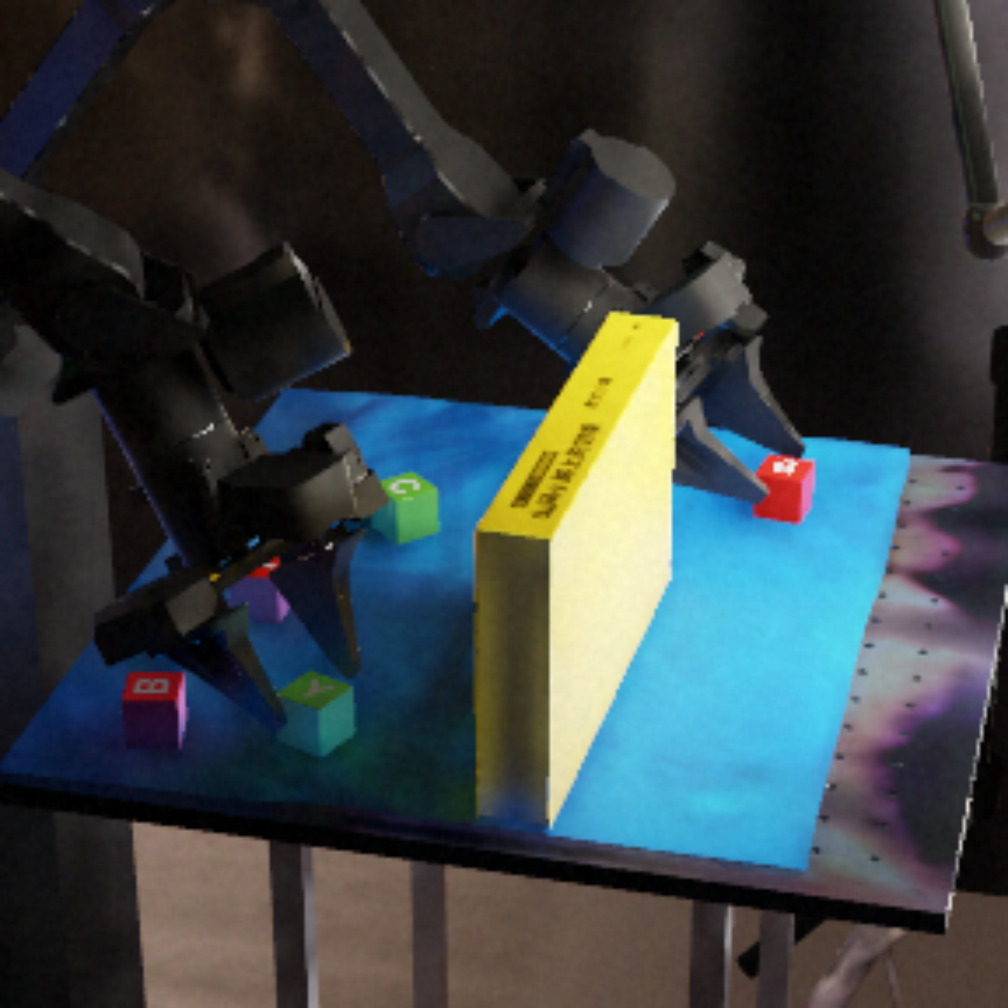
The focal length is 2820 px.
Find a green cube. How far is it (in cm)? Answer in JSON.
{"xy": [320, 698], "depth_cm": 148.2}
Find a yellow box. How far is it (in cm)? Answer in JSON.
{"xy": [547, 572], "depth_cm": 135.9}
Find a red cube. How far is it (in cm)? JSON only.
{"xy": [775, 505], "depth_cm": 171.8}
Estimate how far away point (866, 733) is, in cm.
151.2
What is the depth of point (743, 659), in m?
1.576
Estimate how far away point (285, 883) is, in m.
1.580
